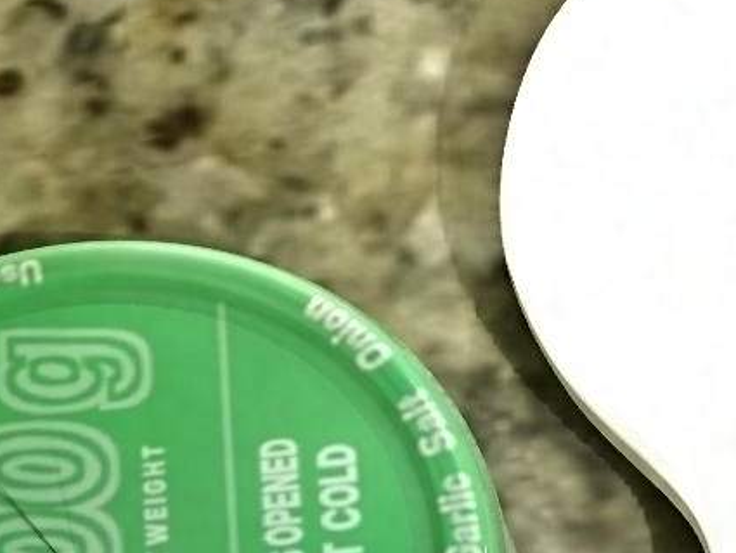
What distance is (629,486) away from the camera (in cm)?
31.8

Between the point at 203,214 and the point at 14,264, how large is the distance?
27mm

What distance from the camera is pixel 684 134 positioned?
33.2 cm

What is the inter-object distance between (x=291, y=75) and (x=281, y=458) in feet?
0.181

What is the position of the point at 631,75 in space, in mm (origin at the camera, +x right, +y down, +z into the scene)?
(24, -18, 332)

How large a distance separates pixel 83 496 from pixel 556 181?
0.054 metres

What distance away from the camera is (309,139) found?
0.343 metres

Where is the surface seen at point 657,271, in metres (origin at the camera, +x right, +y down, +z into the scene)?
(0.026, 0.000, 0.328)

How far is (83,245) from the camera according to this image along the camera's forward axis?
0.318 meters

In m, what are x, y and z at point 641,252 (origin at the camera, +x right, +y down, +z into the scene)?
(0.025, -0.002, 0.328)

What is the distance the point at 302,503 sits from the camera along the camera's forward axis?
0.990 ft

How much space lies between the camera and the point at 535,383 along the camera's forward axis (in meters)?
0.325

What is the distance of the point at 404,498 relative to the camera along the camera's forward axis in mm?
301

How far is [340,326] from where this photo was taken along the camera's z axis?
0.310 m

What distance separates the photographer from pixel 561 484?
31.9cm

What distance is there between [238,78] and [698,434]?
0.062 metres
